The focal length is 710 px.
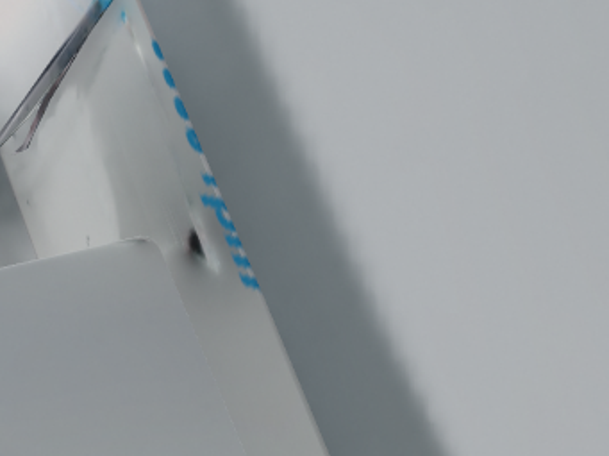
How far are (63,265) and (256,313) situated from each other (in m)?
0.086

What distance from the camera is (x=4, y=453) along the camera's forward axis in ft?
0.863

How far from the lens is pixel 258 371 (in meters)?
0.328

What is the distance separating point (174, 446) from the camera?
0.309m

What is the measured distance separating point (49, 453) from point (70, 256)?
84mm

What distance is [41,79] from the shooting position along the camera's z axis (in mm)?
391

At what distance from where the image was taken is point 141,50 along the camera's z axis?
344 mm

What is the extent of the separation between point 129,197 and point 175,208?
0.038m

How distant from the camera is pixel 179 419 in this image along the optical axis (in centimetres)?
31.6

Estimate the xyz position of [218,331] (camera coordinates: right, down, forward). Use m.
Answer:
(-0.042, 0.049, 0.342)

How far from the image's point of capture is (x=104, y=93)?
0.371 meters

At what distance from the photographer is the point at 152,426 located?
306mm

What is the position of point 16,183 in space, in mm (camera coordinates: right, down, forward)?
(-183, -29, 450)

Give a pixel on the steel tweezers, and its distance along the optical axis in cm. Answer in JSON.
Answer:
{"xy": [66, 58], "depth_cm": 37.4}

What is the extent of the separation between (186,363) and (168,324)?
20 millimetres
